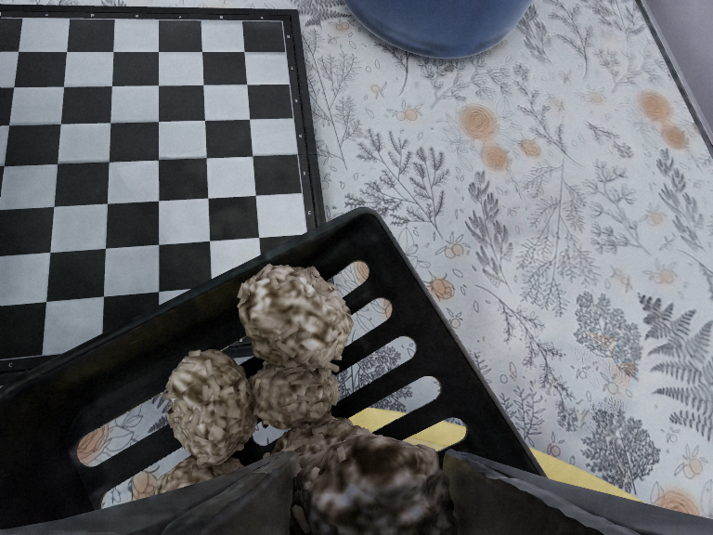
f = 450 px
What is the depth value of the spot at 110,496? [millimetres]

Around 290 millimeters.

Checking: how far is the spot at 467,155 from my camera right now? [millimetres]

That's 421 millimeters.

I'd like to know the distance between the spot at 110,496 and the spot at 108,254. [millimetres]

It's about 159 millimeters.

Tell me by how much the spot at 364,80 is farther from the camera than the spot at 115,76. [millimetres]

I'd say 63 millimeters.

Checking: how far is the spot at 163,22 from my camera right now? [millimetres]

Roughly 397 millimeters from the viewpoint.

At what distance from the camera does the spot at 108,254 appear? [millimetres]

About 321 millimeters from the camera.

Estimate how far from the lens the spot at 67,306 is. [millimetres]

Depth: 305 millimeters.

